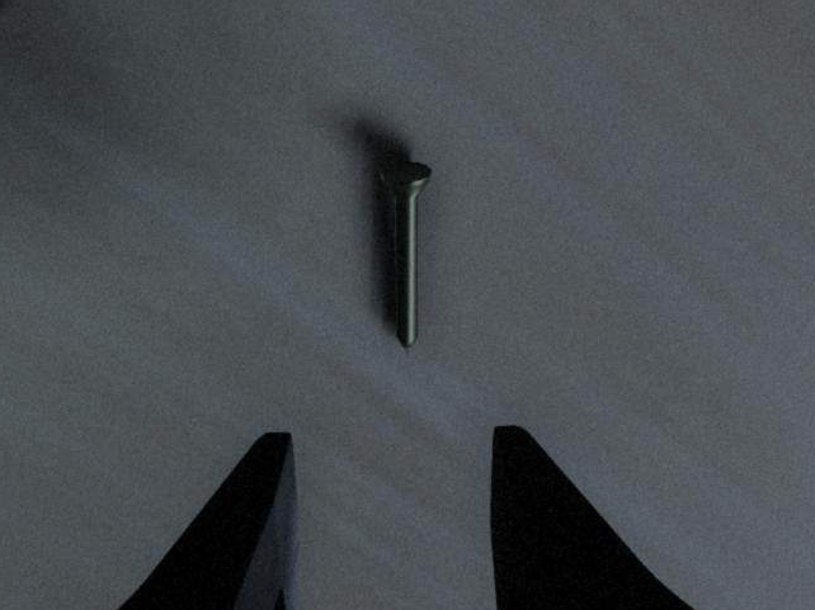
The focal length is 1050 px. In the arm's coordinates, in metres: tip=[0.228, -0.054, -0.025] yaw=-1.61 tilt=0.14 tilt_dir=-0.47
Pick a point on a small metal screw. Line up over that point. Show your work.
Small metal screw: pixel (410, 181)
Going straight down, the gripper lands at: (379, 349)
Offset right in the picture ≈ 0.003 m
Offset up in the picture ≈ 0.025 m
Picture right, in the arm's axes = (cos(yaw), sin(yaw)) = (cos(-1.61), sin(-1.61)) = (-0.039, -0.999)
Picture up, in the arm's axes = (-sin(yaw), cos(yaw)) = (0.999, -0.039)
Move = offset right × picture right + offset up × picture up = 0.003 × (-0.039, -0.999) + 0.025 × (0.999, -0.039) = (0.025, -0.004) m
Goal = tip + move = (0.228, -0.054) + (0.025, -0.004) = (0.253, -0.058) m
Length of the move = √(0.025² + (-0.004)²) = 0.025 m
Lined up before moving (within 0.02 m)? 0.025 ≥ 0.02, so no
